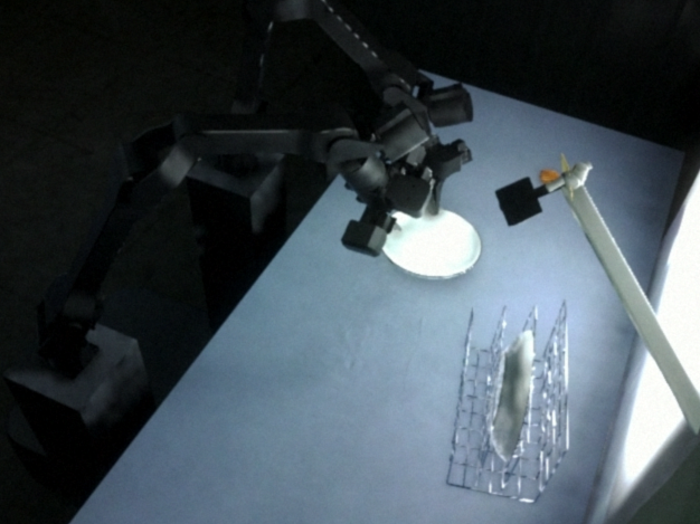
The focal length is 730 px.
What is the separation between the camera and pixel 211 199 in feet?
4.634

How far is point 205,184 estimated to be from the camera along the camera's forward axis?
4.561 ft

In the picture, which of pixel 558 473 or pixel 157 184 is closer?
pixel 157 184

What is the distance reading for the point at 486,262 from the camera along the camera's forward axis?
127.9 centimetres

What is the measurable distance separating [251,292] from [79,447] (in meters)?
0.366

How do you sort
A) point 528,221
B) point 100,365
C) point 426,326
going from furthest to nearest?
point 528,221, point 426,326, point 100,365

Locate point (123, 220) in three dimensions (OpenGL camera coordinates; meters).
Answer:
(-0.287, 0.052, -0.925)

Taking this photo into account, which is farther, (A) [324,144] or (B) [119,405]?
(B) [119,405]

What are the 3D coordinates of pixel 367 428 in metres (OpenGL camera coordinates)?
(0.025, -0.240, -1.051)

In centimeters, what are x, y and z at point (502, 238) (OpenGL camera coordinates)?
(27.6, 4.3, -131.9)

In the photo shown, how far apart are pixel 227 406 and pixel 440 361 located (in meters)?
0.331

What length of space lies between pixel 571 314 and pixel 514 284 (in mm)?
106

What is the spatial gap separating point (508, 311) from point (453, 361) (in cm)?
14.4

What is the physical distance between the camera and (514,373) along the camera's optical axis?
931 mm

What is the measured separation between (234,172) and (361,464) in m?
0.640

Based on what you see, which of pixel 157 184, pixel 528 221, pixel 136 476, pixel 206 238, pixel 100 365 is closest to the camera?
pixel 157 184

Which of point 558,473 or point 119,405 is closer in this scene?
point 558,473

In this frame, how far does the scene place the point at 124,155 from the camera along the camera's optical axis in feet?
2.911

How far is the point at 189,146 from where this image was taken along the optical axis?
0.869 meters

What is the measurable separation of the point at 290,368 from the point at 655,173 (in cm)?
85.5

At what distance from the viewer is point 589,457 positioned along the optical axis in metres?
1.037

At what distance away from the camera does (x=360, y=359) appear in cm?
113.1

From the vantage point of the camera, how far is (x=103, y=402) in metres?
1.107
